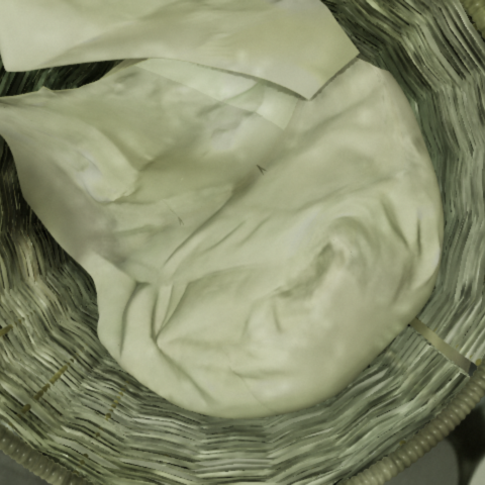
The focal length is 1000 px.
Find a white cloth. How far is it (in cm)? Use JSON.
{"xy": [234, 159], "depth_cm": 50.9}
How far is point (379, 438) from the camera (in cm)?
43.0
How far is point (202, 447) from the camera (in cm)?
48.8
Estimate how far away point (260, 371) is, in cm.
44.5
